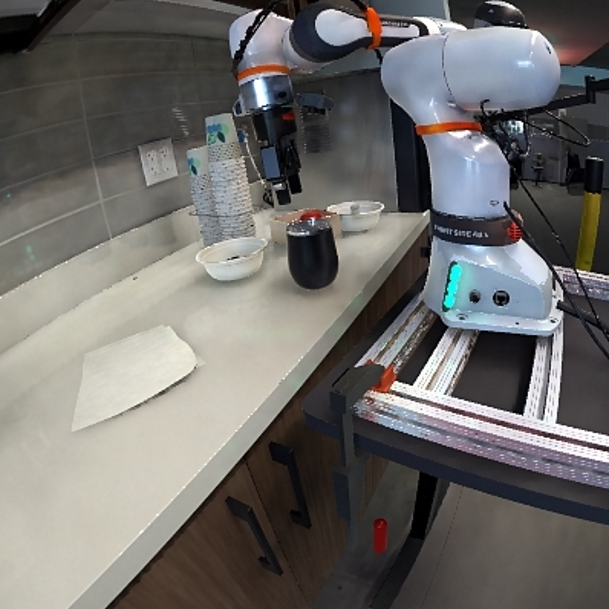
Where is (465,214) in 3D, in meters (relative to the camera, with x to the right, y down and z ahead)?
(0.204, -0.113, 0.428)

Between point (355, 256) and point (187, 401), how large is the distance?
0.485 meters

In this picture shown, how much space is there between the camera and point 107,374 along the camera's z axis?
480 mm

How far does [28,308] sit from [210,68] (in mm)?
874

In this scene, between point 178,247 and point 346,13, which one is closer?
point 346,13

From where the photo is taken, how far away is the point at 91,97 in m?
0.675

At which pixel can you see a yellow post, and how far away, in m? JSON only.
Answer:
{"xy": [594, 196], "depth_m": 0.955}

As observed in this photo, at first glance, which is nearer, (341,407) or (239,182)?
(341,407)

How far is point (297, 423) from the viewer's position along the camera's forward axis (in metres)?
0.532

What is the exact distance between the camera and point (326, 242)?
0.601 metres

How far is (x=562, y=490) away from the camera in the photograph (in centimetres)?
26.9

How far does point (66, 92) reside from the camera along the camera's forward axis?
0.618 metres

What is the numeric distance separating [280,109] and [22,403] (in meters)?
0.616

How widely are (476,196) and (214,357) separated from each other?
40.4cm

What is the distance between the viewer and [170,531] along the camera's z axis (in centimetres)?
29.0

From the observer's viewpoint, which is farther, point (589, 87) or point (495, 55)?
point (589, 87)

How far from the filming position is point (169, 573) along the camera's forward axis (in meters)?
0.312

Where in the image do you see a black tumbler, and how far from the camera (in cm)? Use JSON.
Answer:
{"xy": [315, 254], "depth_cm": 59.9}

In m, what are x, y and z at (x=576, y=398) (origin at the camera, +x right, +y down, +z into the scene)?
(0.344, 0.120, 0.370)
